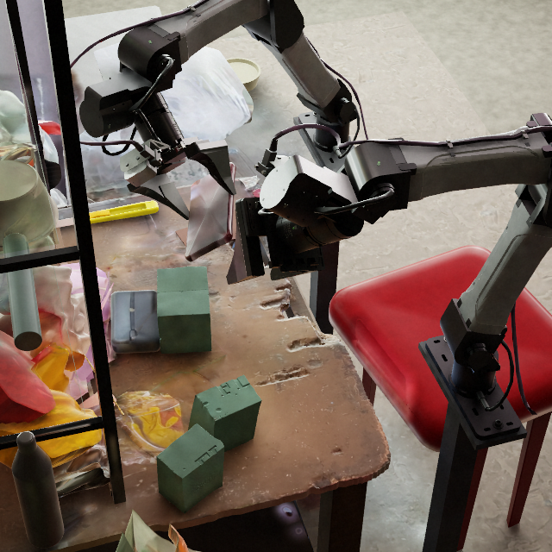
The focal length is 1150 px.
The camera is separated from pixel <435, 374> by 1.73 m.
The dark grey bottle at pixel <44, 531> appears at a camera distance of 1.46 m.
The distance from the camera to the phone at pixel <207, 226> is 1.71 m.
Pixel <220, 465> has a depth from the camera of 1.53 m.
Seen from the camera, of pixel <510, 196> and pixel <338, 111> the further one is pixel <510, 196>.
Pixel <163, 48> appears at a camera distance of 1.63 m.
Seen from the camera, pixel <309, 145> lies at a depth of 2.13 m.
